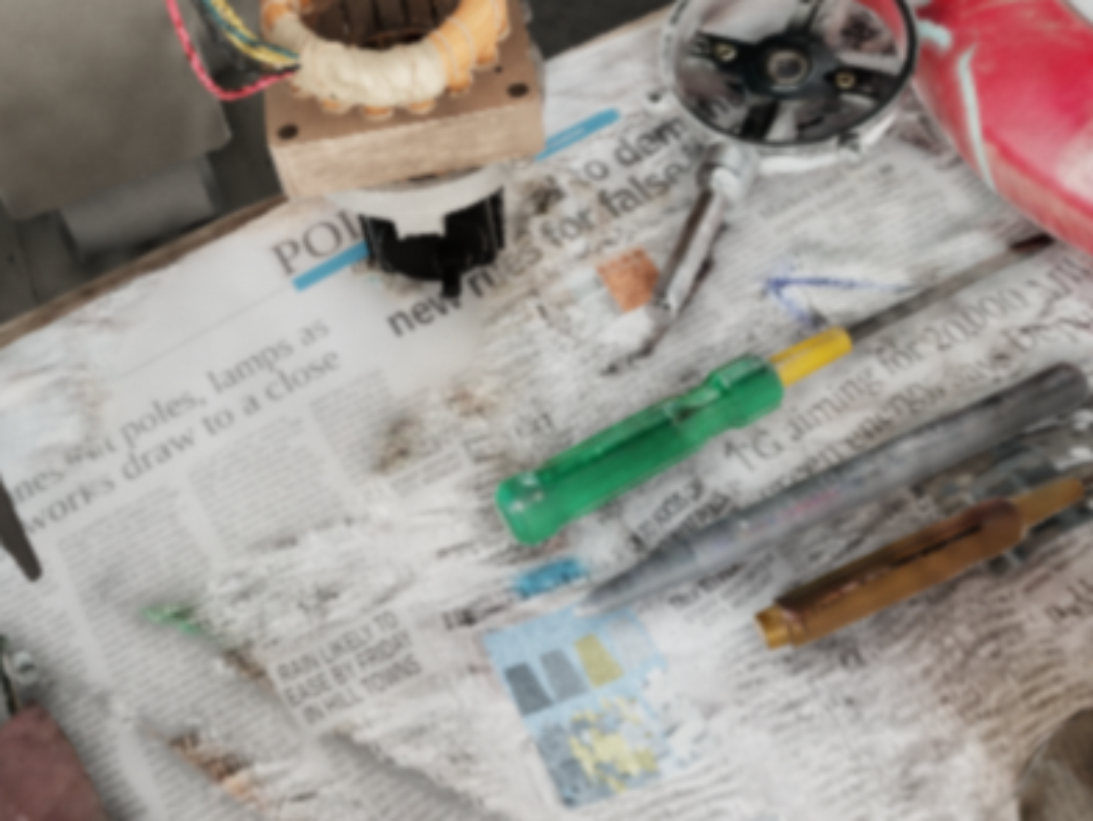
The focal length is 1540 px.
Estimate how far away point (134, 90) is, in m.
1.04
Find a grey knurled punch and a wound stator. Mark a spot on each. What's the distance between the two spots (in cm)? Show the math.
Grey knurled punch: at (1063, 379), depth ≈ 41.6 cm
Wound stator: at (457, 98), depth ≈ 41.4 cm
Gap across the image ≈ 18.1 cm
Depth gap = 41.6 − 41.4 = 0.2 cm
Straight-line distance = √(gap across the image² + depth gap²) = √(18.1² + 0.2²) = 18.1 cm
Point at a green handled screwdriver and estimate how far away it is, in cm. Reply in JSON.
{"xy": [518, 507], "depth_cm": 40.8}
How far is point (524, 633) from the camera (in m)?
0.40
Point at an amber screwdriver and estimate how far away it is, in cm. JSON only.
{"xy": [905, 563], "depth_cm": 38.5}
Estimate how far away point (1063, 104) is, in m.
0.45
